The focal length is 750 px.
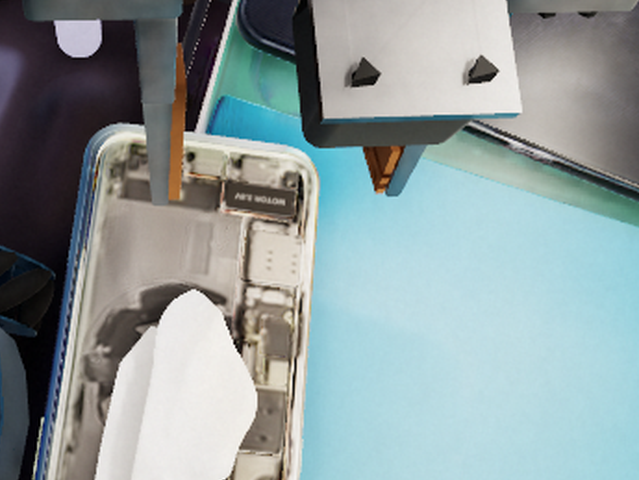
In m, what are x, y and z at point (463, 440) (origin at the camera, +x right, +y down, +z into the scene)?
(0.042, 0.060, 0.236)

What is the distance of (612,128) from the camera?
0.267 metres

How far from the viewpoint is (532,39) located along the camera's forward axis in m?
0.269

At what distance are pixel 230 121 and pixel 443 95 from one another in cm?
14.8

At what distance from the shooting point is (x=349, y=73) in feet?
0.334

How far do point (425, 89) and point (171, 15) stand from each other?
0.049 m

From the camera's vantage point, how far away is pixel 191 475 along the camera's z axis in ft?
0.650

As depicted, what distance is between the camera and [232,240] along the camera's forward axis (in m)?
0.232

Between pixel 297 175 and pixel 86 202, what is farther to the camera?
pixel 297 175

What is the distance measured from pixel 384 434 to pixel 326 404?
0.063ft

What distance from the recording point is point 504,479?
23.6 centimetres

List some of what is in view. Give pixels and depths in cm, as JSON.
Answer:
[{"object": "white wipe", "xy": [184, 414], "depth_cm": 20.0}]

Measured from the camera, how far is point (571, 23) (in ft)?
0.901

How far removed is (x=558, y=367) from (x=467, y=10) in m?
0.167

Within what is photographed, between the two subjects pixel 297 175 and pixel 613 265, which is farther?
pixel 613 265

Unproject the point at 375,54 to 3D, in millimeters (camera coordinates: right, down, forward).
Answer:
(7, -25, 103)

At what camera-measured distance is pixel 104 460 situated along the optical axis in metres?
0.203
